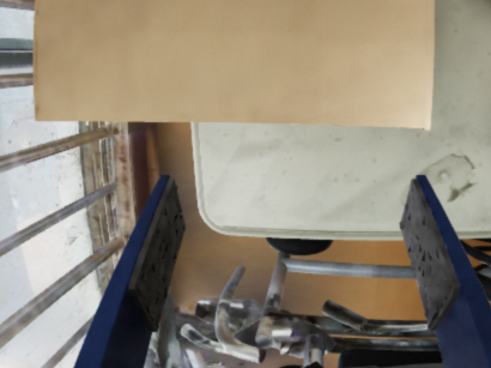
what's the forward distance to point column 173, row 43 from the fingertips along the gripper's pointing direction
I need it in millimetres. 47 mm
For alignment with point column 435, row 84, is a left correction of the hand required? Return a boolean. False
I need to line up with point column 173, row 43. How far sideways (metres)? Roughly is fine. Left by 0.05 m
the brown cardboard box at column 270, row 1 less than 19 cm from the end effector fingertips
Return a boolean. True
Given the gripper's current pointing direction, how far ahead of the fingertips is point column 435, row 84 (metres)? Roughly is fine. 0.12 m
